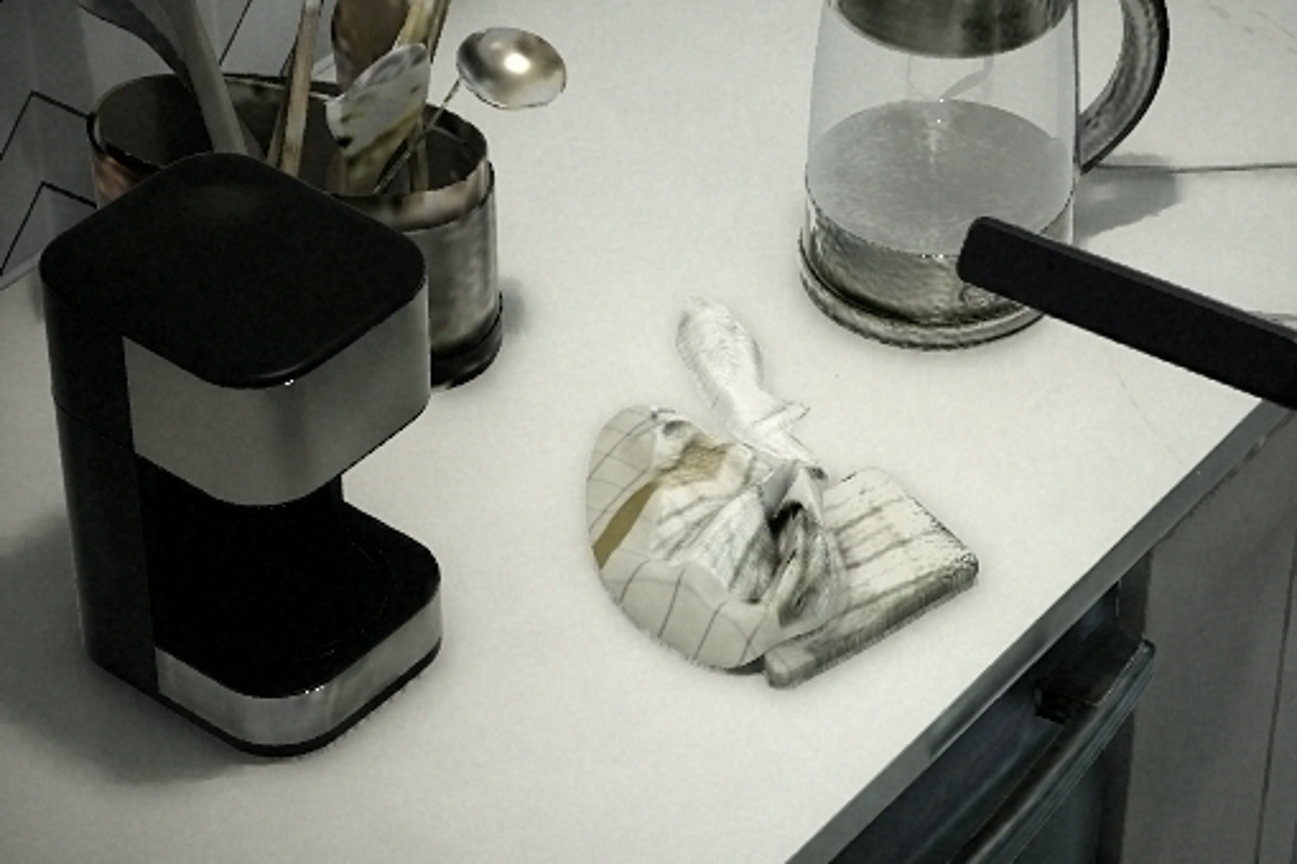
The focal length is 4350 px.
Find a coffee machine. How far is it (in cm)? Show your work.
Location: (225, 434)
Endpoints: (227, 153), (255, 756)
Apparent size = sqrt((255 - 227)^2 + (756 - 153)^2) = 604 px
Actual size ≈ 30.6 cm
Distance = focal length * actual size / apparent size = 4350 * 30.6 / 604 = 220.4 cm
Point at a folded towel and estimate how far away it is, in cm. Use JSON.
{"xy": [928, 556], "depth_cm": 232.6}
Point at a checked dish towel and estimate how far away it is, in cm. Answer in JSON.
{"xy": [702, 551], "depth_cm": 228.4}
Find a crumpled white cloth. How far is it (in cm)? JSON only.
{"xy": [714, 352], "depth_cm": 245.7}
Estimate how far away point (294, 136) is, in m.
2.407
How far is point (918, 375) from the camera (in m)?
2.469
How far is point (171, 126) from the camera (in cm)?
246.3
